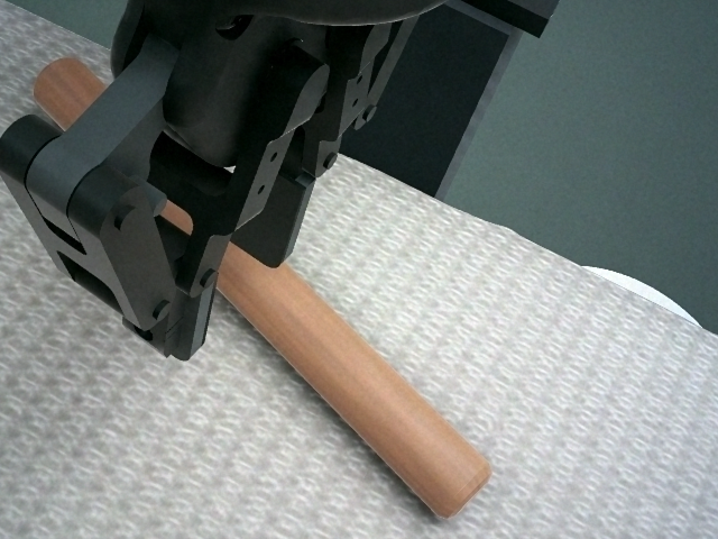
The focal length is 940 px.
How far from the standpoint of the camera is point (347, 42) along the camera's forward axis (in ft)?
0.662

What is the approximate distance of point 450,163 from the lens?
59.4 centimetres

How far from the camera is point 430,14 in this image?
524 mm

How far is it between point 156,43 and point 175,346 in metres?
0.104

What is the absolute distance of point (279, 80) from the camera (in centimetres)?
18.2

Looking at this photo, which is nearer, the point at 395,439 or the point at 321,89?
the point at 321,89

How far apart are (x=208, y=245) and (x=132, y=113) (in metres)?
0.051

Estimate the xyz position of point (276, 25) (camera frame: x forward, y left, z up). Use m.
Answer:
(0.175, 0.015, 0.046)

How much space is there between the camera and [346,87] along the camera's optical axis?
0.215 m

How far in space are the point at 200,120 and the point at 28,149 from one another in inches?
1.21

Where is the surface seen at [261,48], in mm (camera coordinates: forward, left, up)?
(175, 18, 41)

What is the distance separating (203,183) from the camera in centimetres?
20.5

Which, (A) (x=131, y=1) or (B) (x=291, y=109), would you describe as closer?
(A) (x=131, y=1)

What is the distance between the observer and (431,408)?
0.327 m

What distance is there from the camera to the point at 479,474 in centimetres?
31.3

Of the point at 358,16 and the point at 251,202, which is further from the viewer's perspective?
the point at 251,202

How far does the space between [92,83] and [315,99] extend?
0.214 meters

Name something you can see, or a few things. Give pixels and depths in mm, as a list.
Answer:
- light brown rod (440, 474): 312 mm
